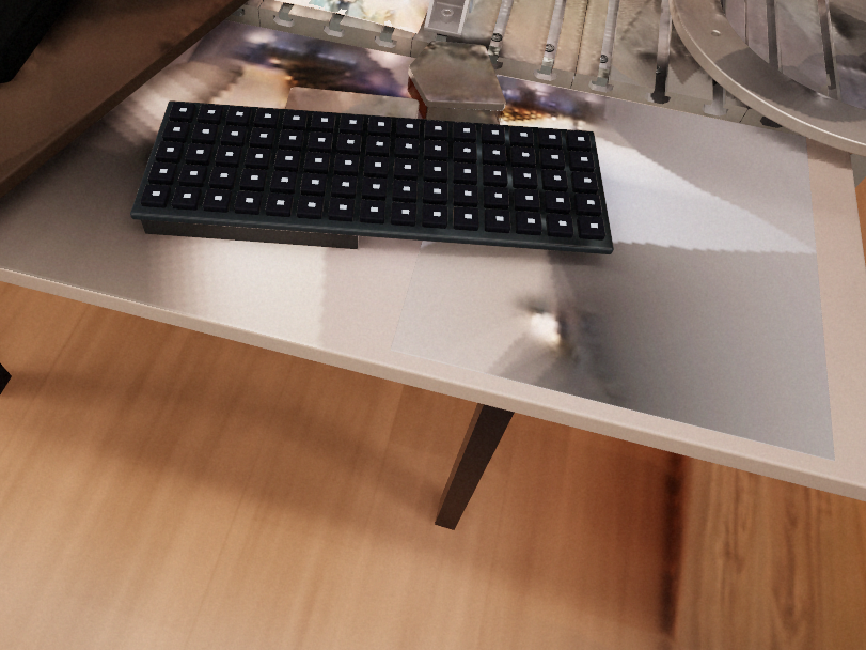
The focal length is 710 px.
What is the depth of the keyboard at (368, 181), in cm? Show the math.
Physical size ≈ 27.9 cm
Edge pixels: (146, 166), (605, 199)
Size in the image = √((605 - 146)² + (199 - 166)²) = 460 px
Depth = focal length × physical size / size in the image = 710 × 27.9 / 460 = 43.1 cm
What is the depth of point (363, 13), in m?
0.53
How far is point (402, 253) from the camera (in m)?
0.43
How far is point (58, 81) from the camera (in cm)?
46.7
